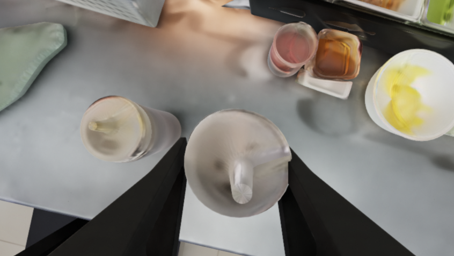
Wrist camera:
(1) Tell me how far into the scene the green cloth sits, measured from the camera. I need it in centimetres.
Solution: It's roughly 29.6 cm from the lens.
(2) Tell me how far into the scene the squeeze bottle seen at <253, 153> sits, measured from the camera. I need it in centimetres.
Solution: It's roughly 9.3 cm from the lens.
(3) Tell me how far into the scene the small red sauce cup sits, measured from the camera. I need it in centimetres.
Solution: It's roughly 28.9 cm from the lens.
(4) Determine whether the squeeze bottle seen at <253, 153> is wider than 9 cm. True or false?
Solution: False.
